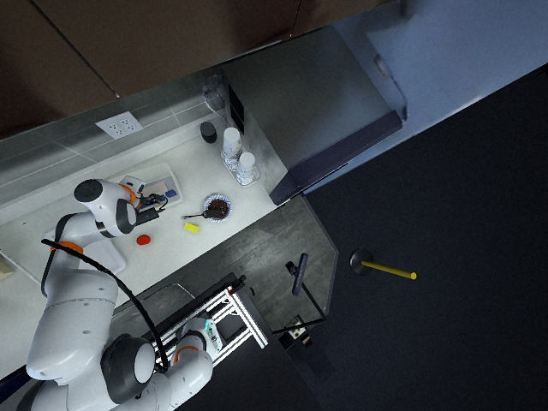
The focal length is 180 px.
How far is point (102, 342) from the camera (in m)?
0.363
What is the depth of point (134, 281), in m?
0.864
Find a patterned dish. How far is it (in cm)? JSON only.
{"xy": [213, 197], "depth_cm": 95.6}
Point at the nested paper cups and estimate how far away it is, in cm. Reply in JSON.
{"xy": [229, 139], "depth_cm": 70.5}
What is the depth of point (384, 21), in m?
0.633
